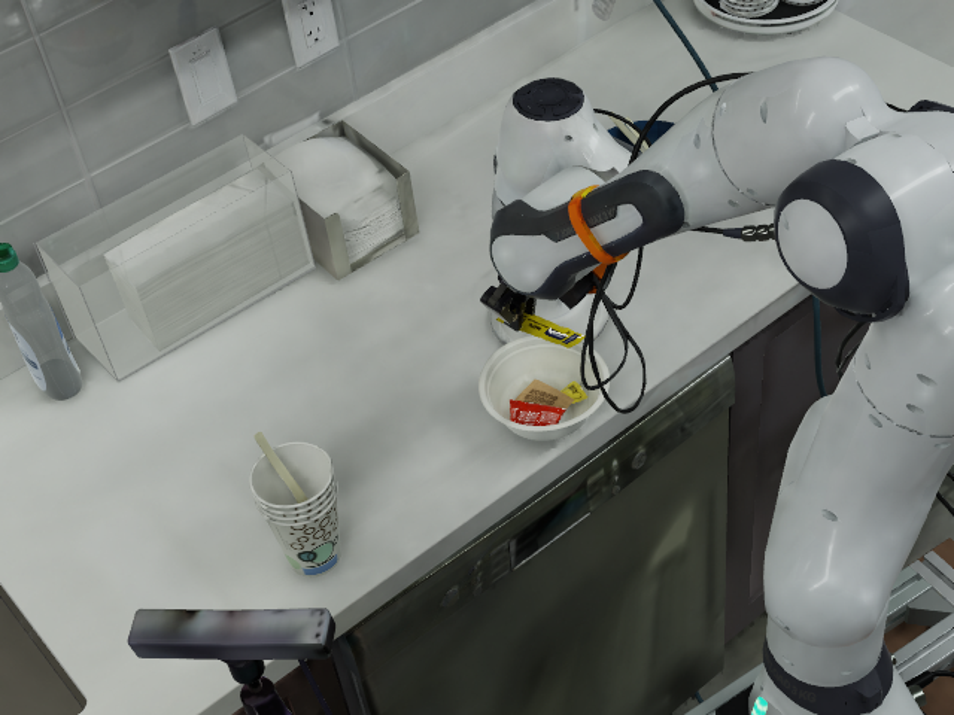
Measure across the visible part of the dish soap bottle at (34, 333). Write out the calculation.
Actual span ≈ 5.5 cm
Opposite edges: (16, 342), (57, 323)
Apparent span = √((57 - 16)² + (342 - 323)²) = 45 px
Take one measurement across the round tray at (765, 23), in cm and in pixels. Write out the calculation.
Actual span ≈ 17.6 cm
Opposite edges: (706, 17), (824, 17)
Apparent span = 824 - 706 = 118 px
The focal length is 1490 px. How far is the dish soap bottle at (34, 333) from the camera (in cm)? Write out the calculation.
Distance = focal length × actual span / apparent span = 1490 × 5.5 / 45 = 182.1 cm
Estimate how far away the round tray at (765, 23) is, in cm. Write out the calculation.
Distance = focal length × actual span / apparent span = 1490 × 17.6 / 118 = 222.2 cm
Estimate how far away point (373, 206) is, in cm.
195.6
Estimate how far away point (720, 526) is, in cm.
210.3
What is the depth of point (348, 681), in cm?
172.8
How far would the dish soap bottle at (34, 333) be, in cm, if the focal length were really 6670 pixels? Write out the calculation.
Distance = focal length × actual span / apparent span = 6670 × 5.5 / 45 = 815.2 cm
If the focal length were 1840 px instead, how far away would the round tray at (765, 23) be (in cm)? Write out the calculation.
Distance = focal length × actual span / apparent span = 1840 × 17.6 / 118 = 274.4 cm
